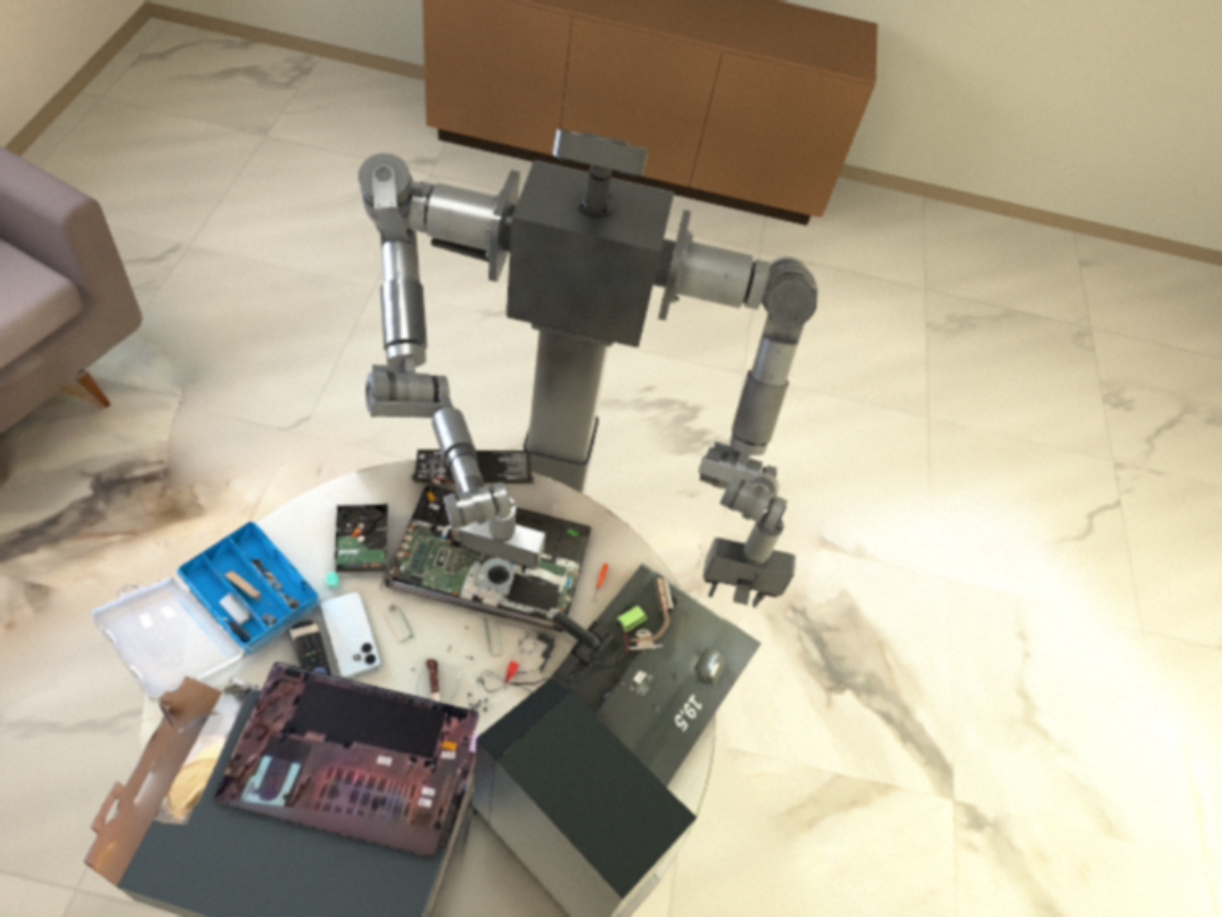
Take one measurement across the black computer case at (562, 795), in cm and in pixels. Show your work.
Actual size ≈ 30.2 cm
Opposite edges: (493, 724), (647, 881)
Apparent size = √((647 - 493)² + (881 - 724)²) = 220 px
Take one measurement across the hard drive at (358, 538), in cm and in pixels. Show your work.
Actual size ≈ 10.1 cm
Opposite edges: (336, 538), (387, 538)
Apparent size = 387 - 336 = 51 px
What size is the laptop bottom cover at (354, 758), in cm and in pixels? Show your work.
Actual size ≈ 35.9 cm
Opposite edges: (243, 731), (456, 784)
Apparent size = √((456 - 243)² + (784 - 731)²) = 219 px
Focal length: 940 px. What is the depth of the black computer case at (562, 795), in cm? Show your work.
Depth = focal length × actual size / apparent size = 940 × 30.2 / 220 = 129.0 cm
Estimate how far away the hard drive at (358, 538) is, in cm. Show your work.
Depth = focal length × actual size / apparent size = 940 × 10.1 / 51 = 186.2 cm
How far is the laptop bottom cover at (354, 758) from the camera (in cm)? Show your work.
Depth = focal length × actual size / apparent size = 940 × 35.9 / 219 = 154.1 cm
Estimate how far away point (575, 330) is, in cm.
185.6
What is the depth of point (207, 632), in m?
1.720
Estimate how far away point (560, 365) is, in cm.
196.4
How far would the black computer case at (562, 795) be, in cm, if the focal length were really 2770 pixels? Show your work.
Depth = focal length × actual size / apparent size = 2770 × 30.2 / 220 = 380.2 cm
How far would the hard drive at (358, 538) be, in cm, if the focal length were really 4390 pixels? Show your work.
Depth = focal length × actual size / apparent size = 4390 × 10.1 / 51 = 869.4 cm
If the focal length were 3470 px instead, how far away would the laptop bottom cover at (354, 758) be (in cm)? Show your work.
Depth = focal length × actual size / apparent size = 3470 × 35.9 / 219 = 568.8 cm
